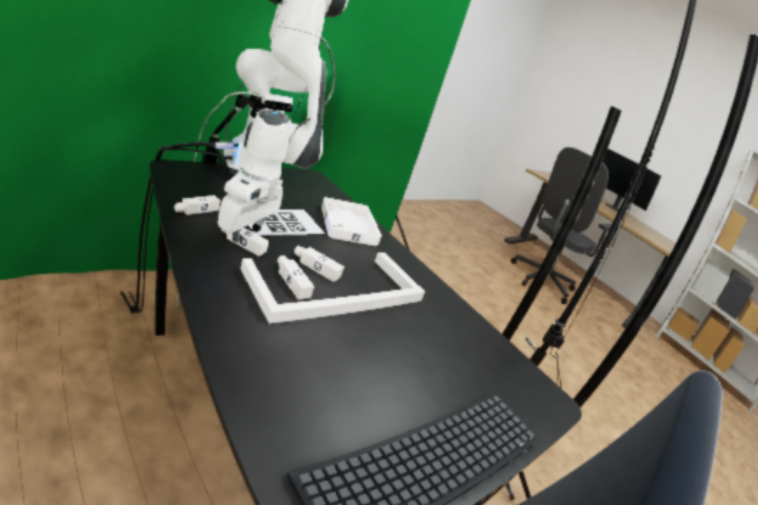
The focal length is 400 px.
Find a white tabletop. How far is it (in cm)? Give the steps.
Pixel: (342, 215)
Edge pixels: (323, 216), (377, 227)
Size in pixels = sqrt((377 - 323)^2 + (227 - 216)^2) = 55 px
Actual size ≈ 16.6 cm
Depth = focal length * actual size / size in pixels = 400 * 16.6 / 55 = 120.7 cm
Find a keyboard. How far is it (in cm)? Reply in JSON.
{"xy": [464, 448], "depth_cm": 53.0}
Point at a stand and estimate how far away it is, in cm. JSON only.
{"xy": [553, 333], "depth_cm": 94.9}
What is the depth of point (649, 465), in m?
0.233
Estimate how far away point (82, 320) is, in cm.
141.3
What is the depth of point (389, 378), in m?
0.674
